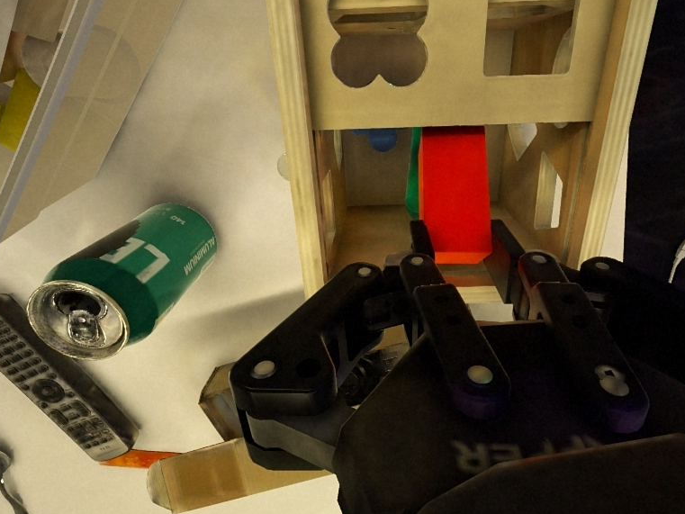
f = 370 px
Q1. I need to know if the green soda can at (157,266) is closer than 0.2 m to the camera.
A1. No.

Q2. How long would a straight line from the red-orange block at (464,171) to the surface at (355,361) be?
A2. About 0.094 m.

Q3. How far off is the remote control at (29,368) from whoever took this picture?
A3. About 0.393 m.

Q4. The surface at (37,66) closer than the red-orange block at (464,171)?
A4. No.

